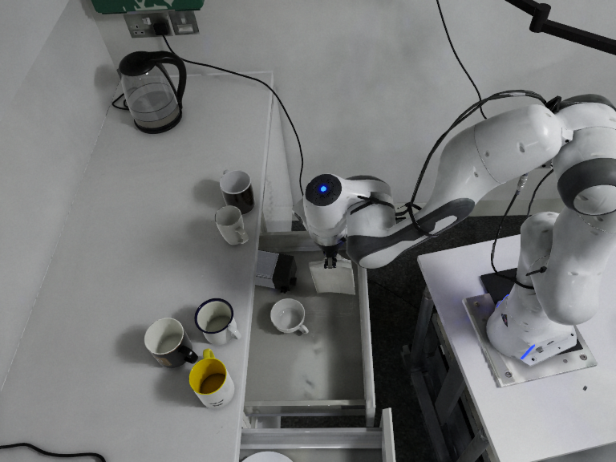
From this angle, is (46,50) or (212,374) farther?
(46,50)

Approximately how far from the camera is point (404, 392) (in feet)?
6.599

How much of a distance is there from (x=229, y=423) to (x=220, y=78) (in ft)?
4.070

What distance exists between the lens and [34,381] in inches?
47.03

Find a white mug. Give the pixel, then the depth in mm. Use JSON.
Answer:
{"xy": [210, 369], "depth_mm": 1140}

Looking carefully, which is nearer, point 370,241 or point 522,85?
point 370,241

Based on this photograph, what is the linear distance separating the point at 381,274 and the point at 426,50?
3.351ft

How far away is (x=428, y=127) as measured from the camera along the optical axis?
205.4 cm

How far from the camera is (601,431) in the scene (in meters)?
1.183

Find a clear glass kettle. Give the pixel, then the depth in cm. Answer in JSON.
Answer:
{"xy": [149, 75], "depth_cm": 154.6}

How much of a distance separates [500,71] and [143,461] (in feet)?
5.530

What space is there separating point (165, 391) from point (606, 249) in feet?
3.166

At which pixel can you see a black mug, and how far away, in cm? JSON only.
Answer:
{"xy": [159, 334], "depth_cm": 120.2}

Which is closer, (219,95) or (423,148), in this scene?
(219,95)

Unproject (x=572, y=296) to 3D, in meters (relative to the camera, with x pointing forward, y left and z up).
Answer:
(0.959, -0.505, -0.125)

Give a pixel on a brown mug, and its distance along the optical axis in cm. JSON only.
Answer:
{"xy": [239, 187], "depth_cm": 147.5}

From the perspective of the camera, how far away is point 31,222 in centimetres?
132.1

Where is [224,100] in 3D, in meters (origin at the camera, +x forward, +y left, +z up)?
(1.768, 0.295, 0.459)

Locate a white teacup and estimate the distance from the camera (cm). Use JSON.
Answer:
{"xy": [293, 314], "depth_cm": 146.9}

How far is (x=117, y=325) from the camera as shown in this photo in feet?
4.164

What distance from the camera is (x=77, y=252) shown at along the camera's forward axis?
1.414m

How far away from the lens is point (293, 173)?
228.8 cm
